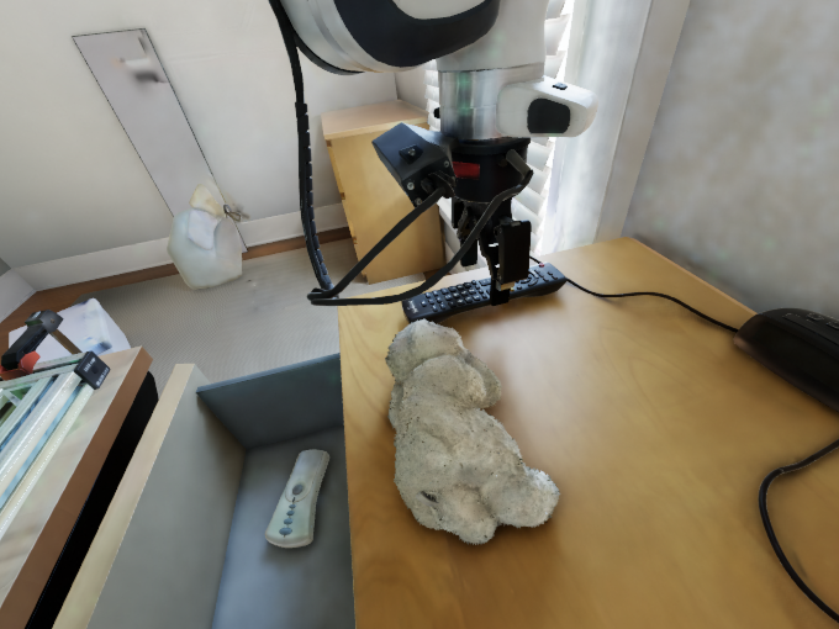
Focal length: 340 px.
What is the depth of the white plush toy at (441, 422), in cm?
26.4
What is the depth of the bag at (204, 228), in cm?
193.7
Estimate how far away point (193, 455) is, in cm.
44.0
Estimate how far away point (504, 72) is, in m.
0.245
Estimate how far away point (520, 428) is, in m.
0.301
